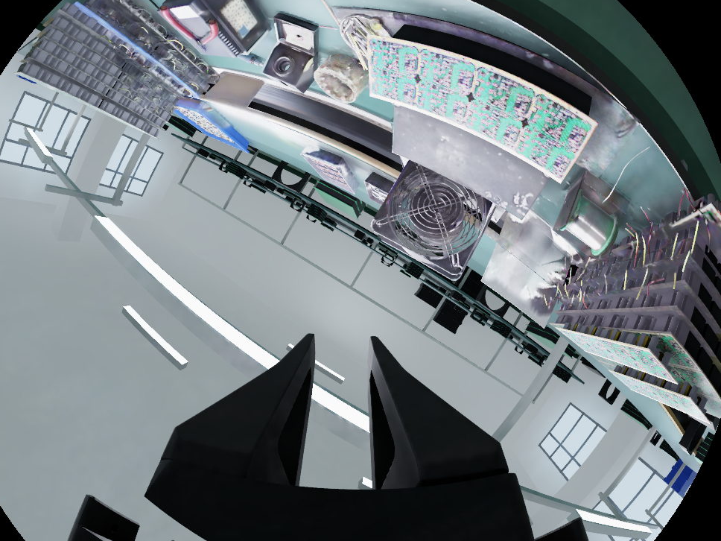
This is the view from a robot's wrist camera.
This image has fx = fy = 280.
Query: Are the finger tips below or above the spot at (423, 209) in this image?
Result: below
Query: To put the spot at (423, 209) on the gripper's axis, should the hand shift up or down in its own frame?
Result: down
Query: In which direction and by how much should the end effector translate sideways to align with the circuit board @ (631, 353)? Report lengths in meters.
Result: 0.404 meters right
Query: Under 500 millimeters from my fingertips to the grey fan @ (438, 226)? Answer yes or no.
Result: yes
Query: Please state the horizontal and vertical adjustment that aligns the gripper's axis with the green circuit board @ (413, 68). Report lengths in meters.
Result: 0.081 meters right / 0.188 meters up
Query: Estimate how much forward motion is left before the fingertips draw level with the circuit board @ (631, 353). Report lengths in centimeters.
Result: 7.3 centimeters
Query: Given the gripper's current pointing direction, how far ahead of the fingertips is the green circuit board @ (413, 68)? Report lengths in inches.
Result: 10.8 inches
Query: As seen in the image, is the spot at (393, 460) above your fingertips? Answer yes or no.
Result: no
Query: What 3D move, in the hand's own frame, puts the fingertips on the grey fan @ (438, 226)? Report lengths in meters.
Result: 0.152 meters right / 0.047 meters down / 0.346 meters forward
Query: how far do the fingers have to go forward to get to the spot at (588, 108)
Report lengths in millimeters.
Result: 165 millimeters
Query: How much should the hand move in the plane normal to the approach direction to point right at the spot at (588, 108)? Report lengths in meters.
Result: 0.267 meters right / 0.169 meters up
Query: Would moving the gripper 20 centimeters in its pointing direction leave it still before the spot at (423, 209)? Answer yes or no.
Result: yes
